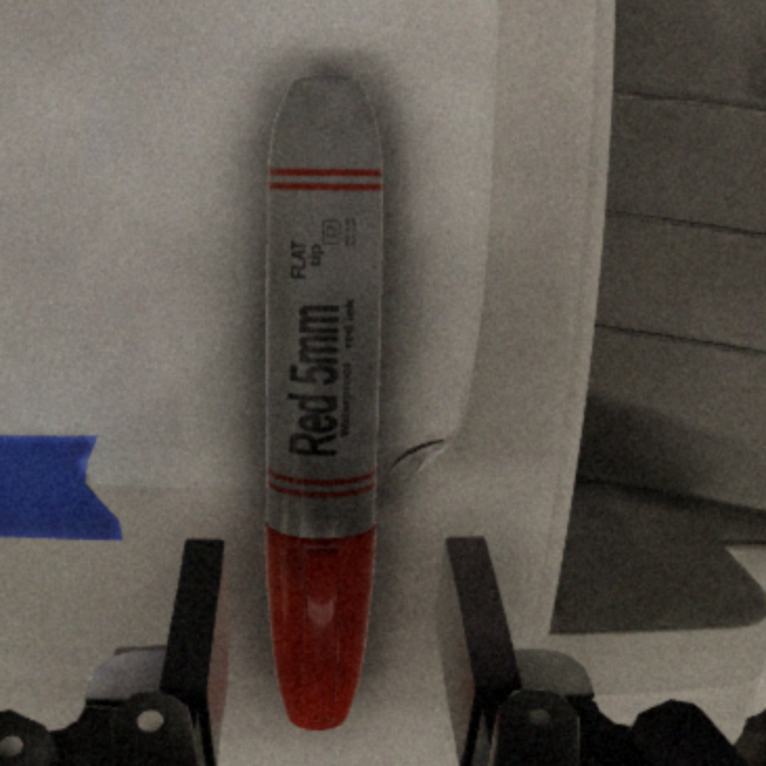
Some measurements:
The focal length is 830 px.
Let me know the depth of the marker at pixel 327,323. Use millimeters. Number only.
145
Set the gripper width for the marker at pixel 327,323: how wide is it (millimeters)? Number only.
21
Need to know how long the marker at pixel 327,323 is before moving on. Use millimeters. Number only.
85
